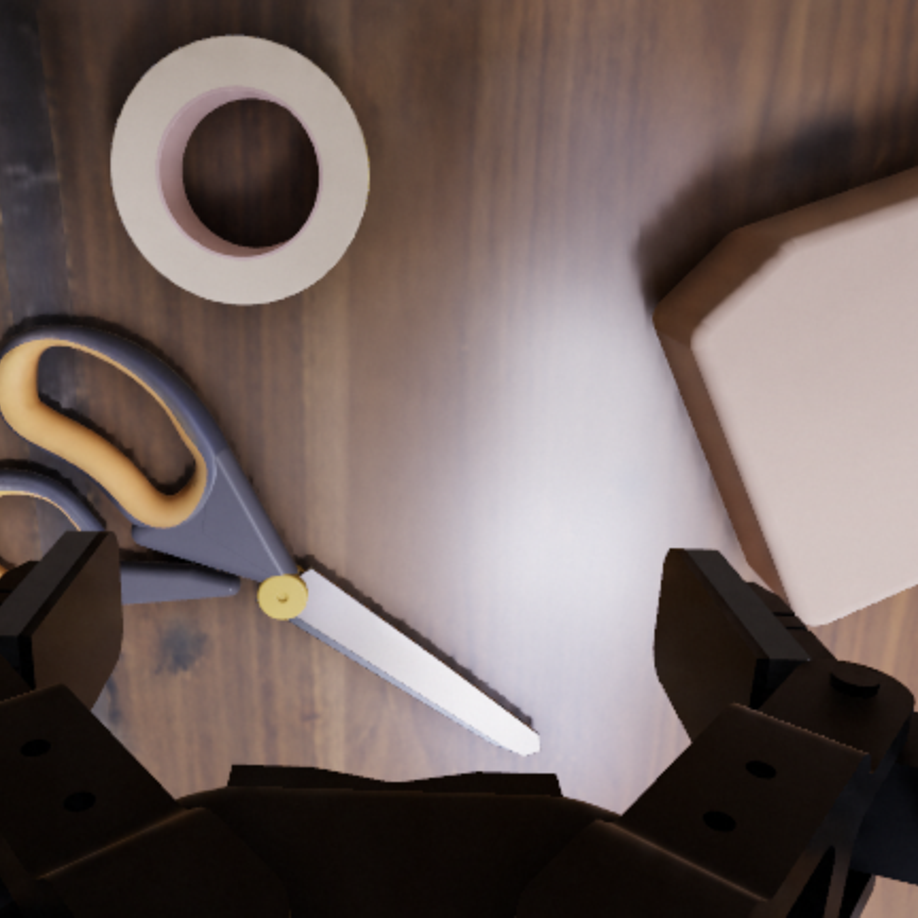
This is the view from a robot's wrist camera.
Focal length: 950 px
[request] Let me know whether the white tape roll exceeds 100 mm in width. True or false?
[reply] false
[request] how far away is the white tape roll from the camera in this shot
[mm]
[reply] ~231 mm
